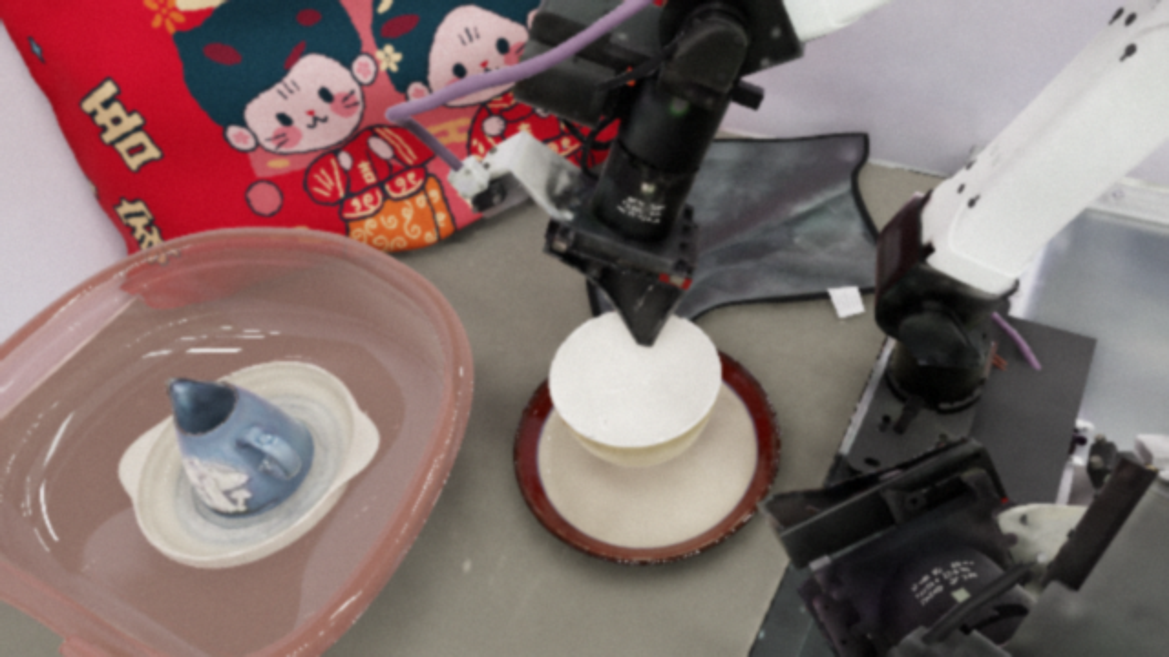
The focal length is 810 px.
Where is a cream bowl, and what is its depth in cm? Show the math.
Position in the image: (658, 413)
Edge pixels: (549, 384), (717, 394)
Span in pixels = √((717 − 549)² + (394 − 384)²) = 168 px
True span ≈ 11.6 cm
Depth = focal length × true span / span in pixels = 810 × 11.6 / 168 = 55.9 cm
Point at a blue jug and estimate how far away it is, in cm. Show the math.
Position in the image: (234, 475)
Edge pixels: (233, 383), (260, 514)
Span in pixels = √((260 − 233)² + (514 − 383)²) = 134 px
True span ≈ 10.8 cm
Depth = focal length × true span / span in pixels = 810 × 10.8 / 134 = 65.3 cm
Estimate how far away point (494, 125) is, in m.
0.791
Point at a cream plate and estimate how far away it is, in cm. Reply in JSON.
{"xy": [344, 449], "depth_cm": 67.1}
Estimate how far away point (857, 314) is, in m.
0.694
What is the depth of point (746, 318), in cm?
71.0
